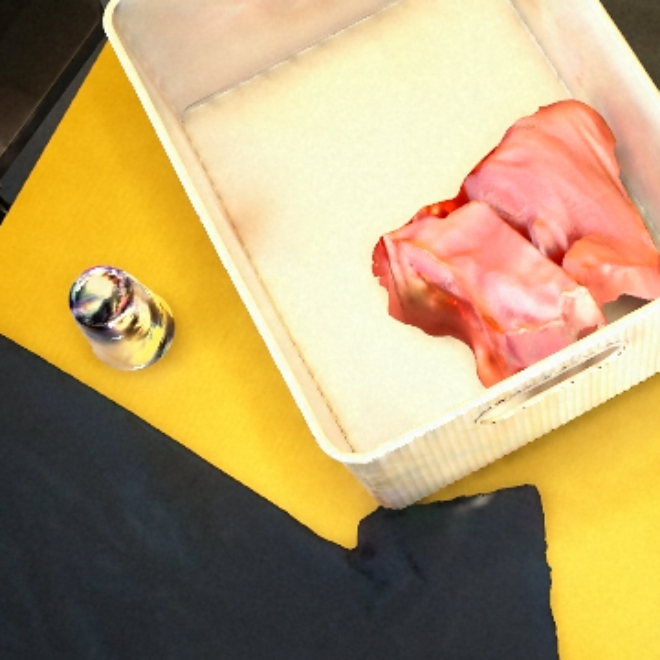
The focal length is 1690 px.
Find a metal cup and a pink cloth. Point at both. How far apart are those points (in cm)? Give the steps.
Metal cup: pixel (98, 299), depth ≈ 117.8 cm
Pink cloth: pixel (495, 248), depth ≈ 113.9 cm
Difference in the image plane ≈ 27.7 cm
Depth difference = 117.8 - 113.9 = 3.9 cm
Total distance = √(difference in the image plane² + depth difference²) = √(27.7² + 3.9²) = 28.0 cm
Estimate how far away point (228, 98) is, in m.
1.29
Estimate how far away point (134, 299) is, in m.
1.17
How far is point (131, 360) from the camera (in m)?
1.22
